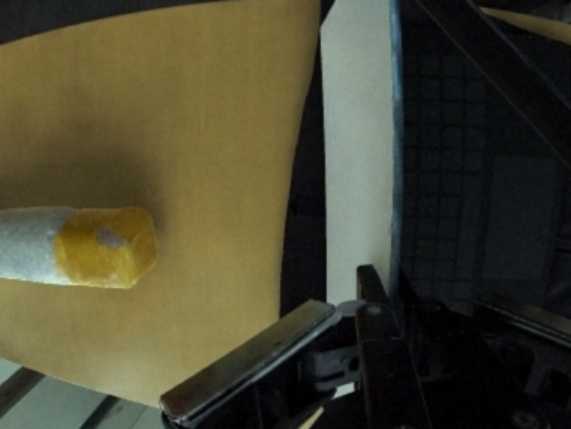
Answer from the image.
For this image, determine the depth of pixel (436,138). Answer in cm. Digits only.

30.5

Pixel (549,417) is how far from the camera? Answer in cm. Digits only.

7.2

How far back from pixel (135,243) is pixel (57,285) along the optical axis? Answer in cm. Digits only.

11.7

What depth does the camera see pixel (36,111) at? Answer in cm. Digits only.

39.4

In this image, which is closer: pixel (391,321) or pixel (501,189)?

pixel (391,321)

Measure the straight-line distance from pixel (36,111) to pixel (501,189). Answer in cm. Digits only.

46.5

